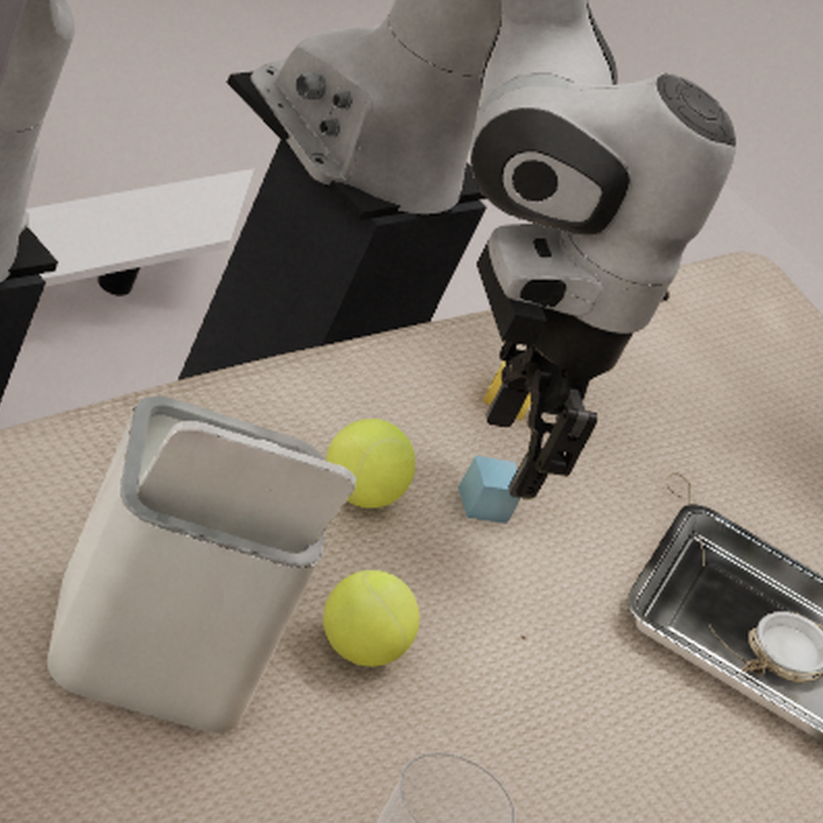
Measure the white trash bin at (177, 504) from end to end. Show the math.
True span: about 20.2 cm
Opposite edges: (134, 710), (253, 425)
Span in pixels = sqrt((253 - 134)^2 + (710 - 425)^2) = 309 px
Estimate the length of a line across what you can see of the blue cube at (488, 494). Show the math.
True span: about 4.8 cm
Opposite edges: (484, 519), (495, 458)
Span in pixels = sqrt((495 - 484)^2 + (519 - 458)^2) = 62 px
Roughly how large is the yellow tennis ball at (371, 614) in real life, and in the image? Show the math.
True span: about 6.8 cm
Opposite edges: (371, 570), (371, 667)
Span in pixels = 667 - 570 = 97 px
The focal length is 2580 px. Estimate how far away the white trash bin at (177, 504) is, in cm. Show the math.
Depth = focal length * true span / span in pixels = 2580 * 20.2 / 309 = 168.7 cm
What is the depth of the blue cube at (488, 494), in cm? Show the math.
Depth = focal length * true span / span in pixels = 2580 * 4.8 / 62 = 199.7 cm
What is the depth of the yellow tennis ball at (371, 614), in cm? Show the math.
Depth = focal length * true span / span in pixels = 2580 * 6.8 / 97 = 180.9 cm
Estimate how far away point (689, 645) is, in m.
1.952
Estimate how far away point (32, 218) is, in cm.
301.8
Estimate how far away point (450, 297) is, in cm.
349.2
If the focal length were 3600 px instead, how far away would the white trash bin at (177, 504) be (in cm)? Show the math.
Depth = focal length * true span / span in pixels = 3600 * 20.2 / 309 = 235.3 cm
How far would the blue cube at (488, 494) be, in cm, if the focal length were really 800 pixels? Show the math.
Depth = focal length * true span / span in pixels = 800 * 4.8 / 62 = 61.9 cm
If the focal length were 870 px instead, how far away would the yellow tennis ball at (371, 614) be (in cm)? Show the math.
Depth = focal length * true span / span in pixels = 870 * 6.8 / 97 = 61.0 cm
